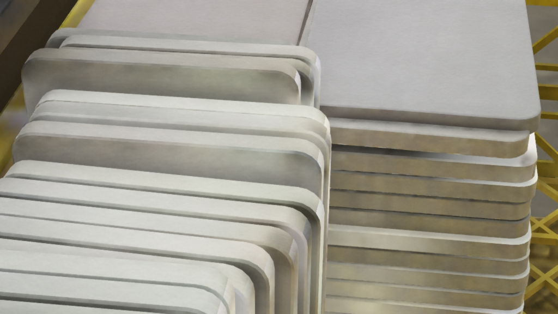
From where this photo was taken, how far away is the thin rectangular slab at (468, 192)? [mm]
=> roughly 314mm
From where this photo was taken, how far away is pixel (117, 223)? [mm]
=> roughly 220mm
From where this photo was taken, how far away is pixel (349, 246)? [mm]
=> roughly 329mm
From where this photo was taken, how far away is pixel (124, 179)? [mm]
=> roughly 234mm
From where this photo was taken, how far away is pixel (254, 282)? [mm]
=> roughly 211mm
From where this photo was taken, how far away is pixel (284, 243)? [mm]
=> roughly 217mm
